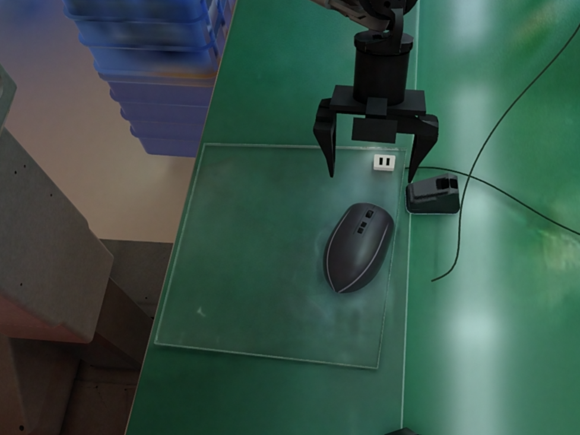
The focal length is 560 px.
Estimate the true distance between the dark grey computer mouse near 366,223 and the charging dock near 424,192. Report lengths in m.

0.094

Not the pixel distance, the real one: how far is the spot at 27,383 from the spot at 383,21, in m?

0.962

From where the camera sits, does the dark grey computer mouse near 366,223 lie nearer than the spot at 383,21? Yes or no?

No

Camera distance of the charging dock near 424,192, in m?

0.731

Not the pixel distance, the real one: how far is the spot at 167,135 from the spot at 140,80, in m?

0.252

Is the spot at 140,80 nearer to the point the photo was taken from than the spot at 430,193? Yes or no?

No

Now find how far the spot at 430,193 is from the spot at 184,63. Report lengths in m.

0.875

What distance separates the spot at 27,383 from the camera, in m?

1.105

